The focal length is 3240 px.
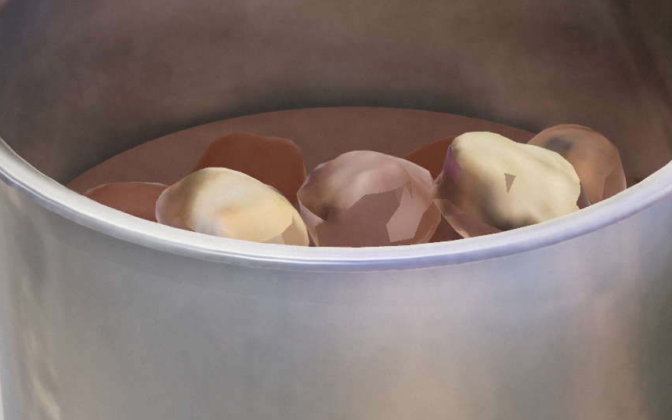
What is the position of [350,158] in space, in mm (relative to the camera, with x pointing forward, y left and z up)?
(730, -3, 12)

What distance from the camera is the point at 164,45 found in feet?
2.557

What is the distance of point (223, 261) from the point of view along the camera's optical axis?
24.91 inches

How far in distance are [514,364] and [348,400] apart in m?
0.035

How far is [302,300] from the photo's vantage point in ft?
2.108

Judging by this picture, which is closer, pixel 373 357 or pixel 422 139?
pixel 373 357

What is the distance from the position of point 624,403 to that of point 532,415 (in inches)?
1.05

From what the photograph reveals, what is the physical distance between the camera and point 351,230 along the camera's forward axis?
2.360 ft

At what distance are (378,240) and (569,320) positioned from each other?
7.1cm

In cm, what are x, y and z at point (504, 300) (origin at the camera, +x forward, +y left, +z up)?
(65.0, -3.4, -1.8)

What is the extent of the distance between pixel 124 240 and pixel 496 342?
78 millimetres

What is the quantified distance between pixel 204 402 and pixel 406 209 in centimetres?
8.3

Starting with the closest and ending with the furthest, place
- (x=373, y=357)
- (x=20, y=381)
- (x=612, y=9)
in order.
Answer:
(x=373, y=357) < (x=20, y=381) < (x=612, y=9)

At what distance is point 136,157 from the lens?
78.2 centimetres

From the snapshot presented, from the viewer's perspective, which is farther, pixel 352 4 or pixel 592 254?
pixel 352 4

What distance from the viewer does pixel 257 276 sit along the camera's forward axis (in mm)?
641

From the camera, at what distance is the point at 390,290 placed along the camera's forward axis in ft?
2.104

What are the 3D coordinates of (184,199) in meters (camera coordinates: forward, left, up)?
(0.713, 0.033, 0.002)

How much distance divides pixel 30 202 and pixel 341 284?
0.071 metres

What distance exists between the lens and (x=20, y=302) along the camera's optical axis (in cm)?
68.9

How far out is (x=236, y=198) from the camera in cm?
70.6

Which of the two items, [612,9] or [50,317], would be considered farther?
[612,9]

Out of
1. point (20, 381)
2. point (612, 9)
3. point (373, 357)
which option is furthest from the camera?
point (612, 9)
